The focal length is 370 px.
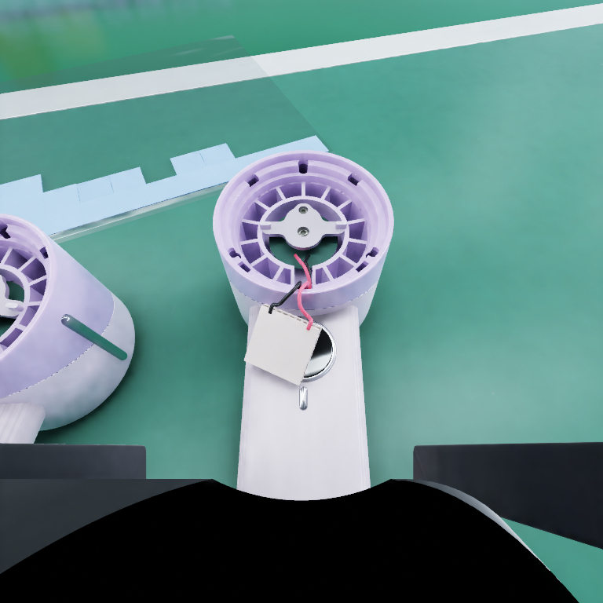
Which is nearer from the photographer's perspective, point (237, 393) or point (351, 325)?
point (351, 325)

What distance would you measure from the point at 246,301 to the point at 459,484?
0.093 meters

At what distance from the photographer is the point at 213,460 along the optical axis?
0.141 meters

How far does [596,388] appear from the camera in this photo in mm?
155

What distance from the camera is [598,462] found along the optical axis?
36 mm

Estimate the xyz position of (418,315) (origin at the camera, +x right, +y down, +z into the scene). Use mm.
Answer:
(56, 7, 176)

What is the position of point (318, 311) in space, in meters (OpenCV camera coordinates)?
(0.006, 0.003, 0.128)

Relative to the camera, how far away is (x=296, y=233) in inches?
5.47

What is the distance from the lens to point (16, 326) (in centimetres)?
11.8

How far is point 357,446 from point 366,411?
4.0 cm

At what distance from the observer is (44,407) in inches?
5.06

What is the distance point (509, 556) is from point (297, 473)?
3.98 inches

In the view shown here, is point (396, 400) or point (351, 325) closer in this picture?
point (351, 325)

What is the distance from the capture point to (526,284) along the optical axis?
0.186 meters

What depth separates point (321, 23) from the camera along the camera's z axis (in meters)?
0.374

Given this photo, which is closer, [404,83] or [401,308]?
[401,308]

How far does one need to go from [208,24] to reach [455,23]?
25.2cm

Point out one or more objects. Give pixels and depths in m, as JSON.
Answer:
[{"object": "handheld fan", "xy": [279, 240], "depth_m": 0.143}]
